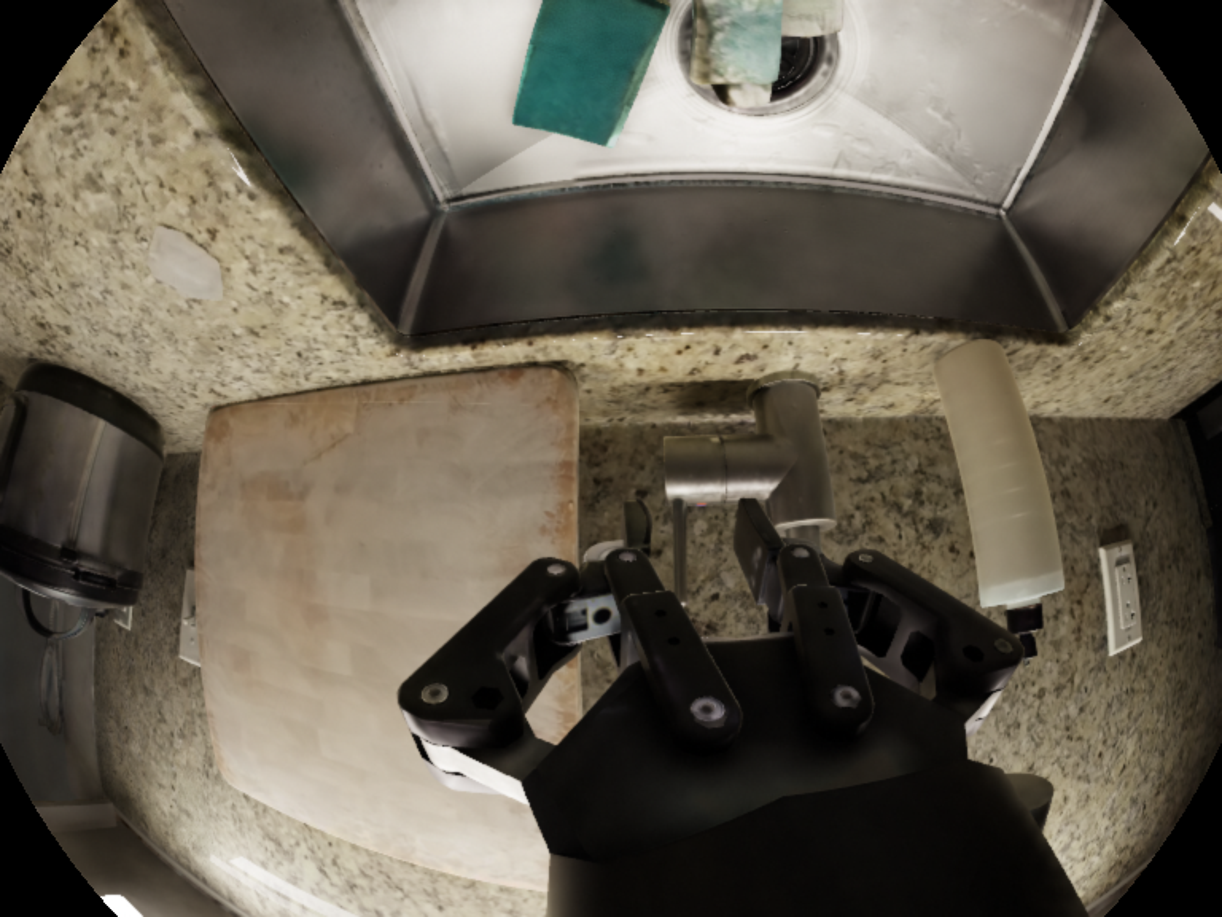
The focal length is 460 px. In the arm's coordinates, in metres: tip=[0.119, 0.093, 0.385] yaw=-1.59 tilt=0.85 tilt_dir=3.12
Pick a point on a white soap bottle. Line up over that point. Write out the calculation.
White soap bottle: pixel (1006, 577)
Where the gripper would land: (652, 117)
Error right in the image ~ 0.206 m
Error up in the image ~ -0.046 m
Image right, in the arm's axes = (cos(yaw), sin(yaw)) = (cos(-1.59), sin(-1.59)) = (-0.019, -1.000)
Image up, in the arm's axes = (-sin(yaw), cos(yaw)) = (1.000, -0.019)
Move = error right * image right + error up * image up = 0.206 * (-0.019, -1.000) + (-0.046) * (1.000, -0.019) = (-0.050, -0.205) m
Goal = tip + move = (0.119, 0.093) + (-0.050, -0.205) = (0.069, -0.112) m
Distance to move = sqrt((-0.050)**2 + (-0.205)**2) = 0.211 m
Lined up to begin with (within 0.02 m)? 0.211 >= 0.02, so no
